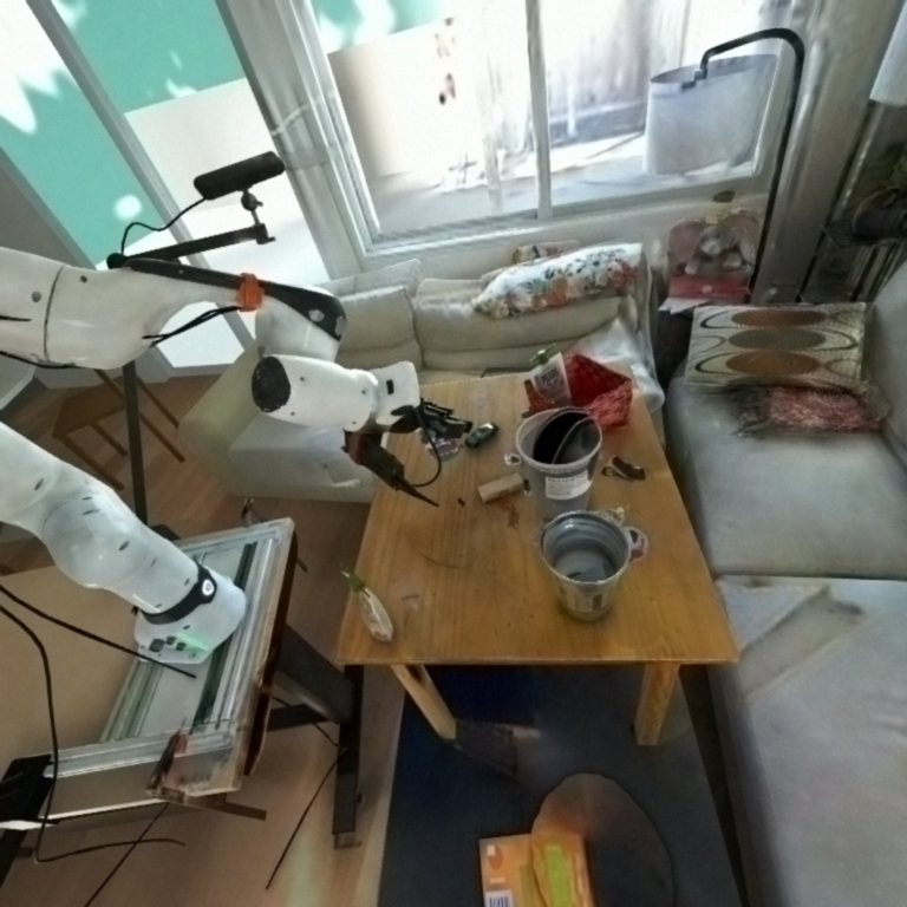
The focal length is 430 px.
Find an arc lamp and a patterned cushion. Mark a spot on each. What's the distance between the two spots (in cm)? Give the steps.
Arc lamp: at (718, 132), depth ≈ 133.2 cm
Patterned cushion: at (782, 351), depth ≈ 137.1 cm
Gap in the image plane ≈ 70.1 cm
Depth gap = 137.1 - 133.2 = 3.9 cm
Total distance = √(gap in the image plane² + depth gap²) = √(70.1² + 3.9²) = 70.2 cm
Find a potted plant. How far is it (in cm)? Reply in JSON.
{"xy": [874, 224], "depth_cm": 152.6}
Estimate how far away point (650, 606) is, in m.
0.552
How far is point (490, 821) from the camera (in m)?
0.849
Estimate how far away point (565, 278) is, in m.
1.750
